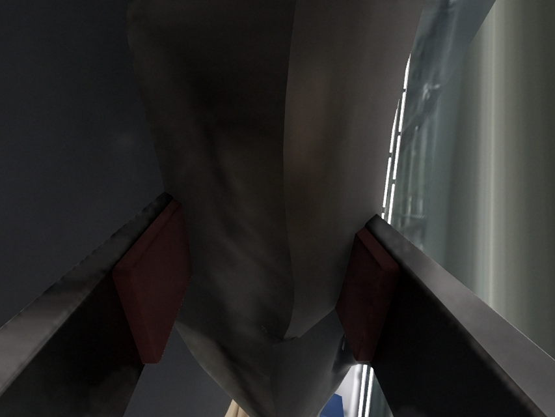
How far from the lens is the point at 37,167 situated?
0.226 feet

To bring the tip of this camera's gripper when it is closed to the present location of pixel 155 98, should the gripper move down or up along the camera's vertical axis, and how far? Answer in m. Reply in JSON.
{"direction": "up", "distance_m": 0.023}

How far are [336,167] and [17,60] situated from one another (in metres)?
0.10

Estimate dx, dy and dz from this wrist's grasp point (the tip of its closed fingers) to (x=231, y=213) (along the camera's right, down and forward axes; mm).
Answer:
(-1, -2, -37)

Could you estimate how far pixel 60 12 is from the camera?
0.07 meters

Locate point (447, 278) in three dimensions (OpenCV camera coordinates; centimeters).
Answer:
(2.3, 1.0, 3.4)

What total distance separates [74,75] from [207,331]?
98 millimetres

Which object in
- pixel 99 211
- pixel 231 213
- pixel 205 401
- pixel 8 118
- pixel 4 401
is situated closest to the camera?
pixel 4 401

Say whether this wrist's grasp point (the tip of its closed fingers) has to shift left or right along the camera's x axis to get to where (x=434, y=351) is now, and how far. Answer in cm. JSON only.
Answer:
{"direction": "right", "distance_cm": 2.7}

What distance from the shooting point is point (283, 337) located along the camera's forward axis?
5.0 cm

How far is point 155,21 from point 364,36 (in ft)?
0.10

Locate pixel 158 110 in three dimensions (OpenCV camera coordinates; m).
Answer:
(-0.023, -0.019, 0.043)

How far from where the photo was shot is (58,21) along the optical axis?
0.224 feet

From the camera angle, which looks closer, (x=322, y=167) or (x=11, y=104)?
(x=322, y=167)

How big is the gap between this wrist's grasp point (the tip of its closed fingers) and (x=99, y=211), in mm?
70

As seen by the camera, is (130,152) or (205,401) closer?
(130,152)

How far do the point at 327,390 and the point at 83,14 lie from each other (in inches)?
5.73

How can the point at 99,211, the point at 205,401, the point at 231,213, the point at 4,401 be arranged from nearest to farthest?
the point at 4,401
the point at 231,213
the point at 99,211
the point at 205,401

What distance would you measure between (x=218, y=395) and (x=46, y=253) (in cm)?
25.4

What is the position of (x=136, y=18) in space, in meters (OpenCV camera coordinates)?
(-0.024, -0.031, 0.036)

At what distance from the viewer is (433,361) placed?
0.101 feet

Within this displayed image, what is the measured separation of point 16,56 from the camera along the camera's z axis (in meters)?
0.06

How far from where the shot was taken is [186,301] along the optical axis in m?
0.07

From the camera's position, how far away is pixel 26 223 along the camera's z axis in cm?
6.8

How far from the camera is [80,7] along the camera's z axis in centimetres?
7.3

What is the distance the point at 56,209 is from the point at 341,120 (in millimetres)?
101

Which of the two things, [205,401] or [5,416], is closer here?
[5,416]
